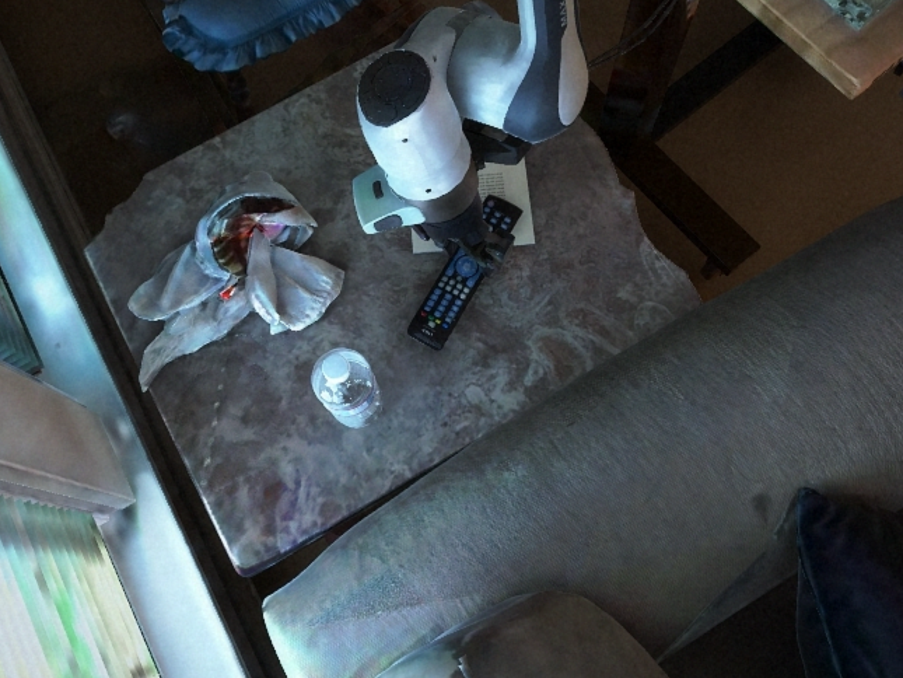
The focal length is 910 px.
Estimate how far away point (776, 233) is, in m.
1.699
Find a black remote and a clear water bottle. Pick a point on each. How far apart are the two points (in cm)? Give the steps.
Black remote: pixel (436, 313), depth ≈ 108.3 cm
Clear water bottle: pixel (361, 392), depth ≈ 95.0 cm
Difference across the image ≈ 11.8 cm
Depth difference = 108.3 - 95.0 = 13.3 cm
Total distance = √(difference across the image² + depth difference²) = √(11.8² + 13.3²) = 17.8 cm
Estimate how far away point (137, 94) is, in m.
1.910
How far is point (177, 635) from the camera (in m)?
1.092
